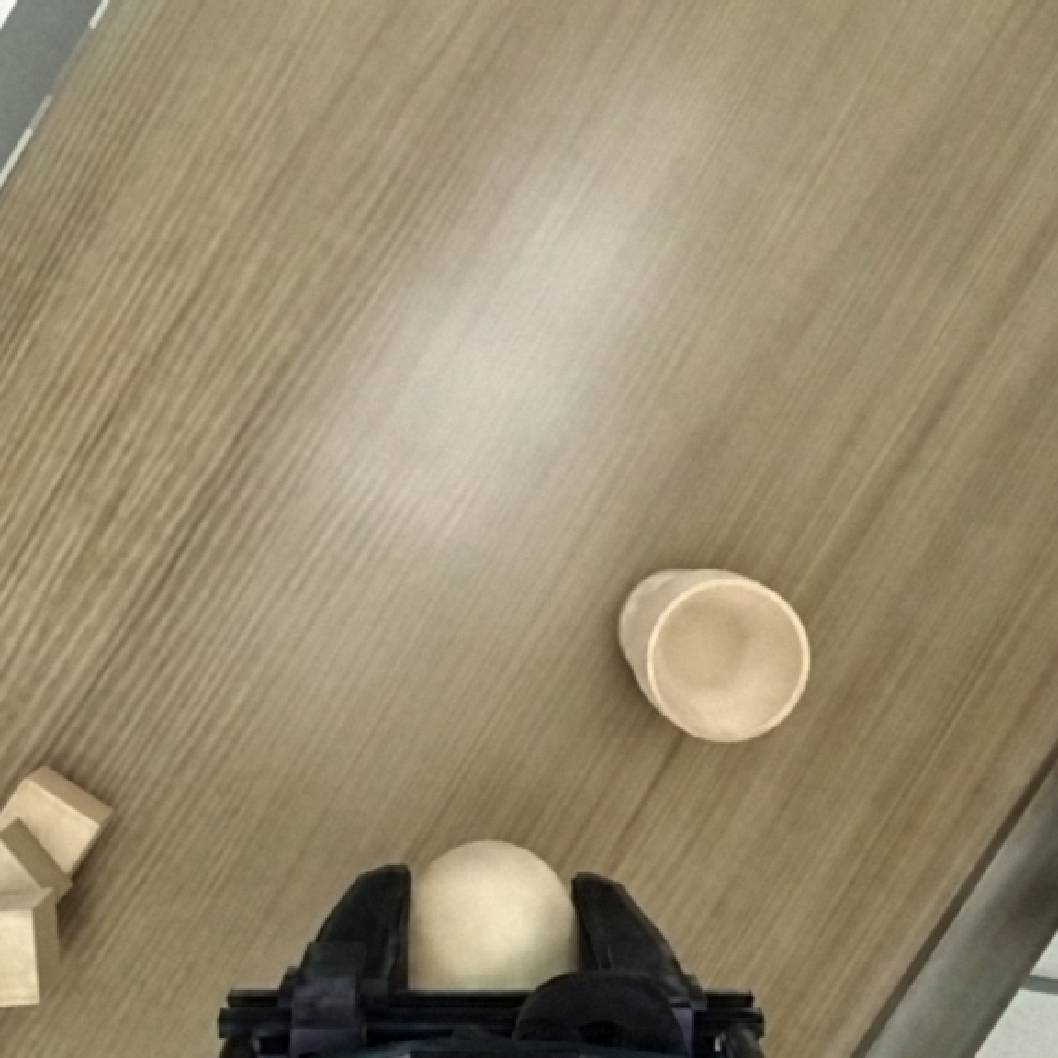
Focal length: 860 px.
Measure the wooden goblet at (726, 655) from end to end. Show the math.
Actual span ≈ 5.2 cm
Endpoints: (624, 655), (810, 655)
Span in pixels = 810 - 624 = 186 px
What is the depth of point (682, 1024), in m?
0.152
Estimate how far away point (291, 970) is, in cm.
16.7
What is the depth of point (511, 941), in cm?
17.7
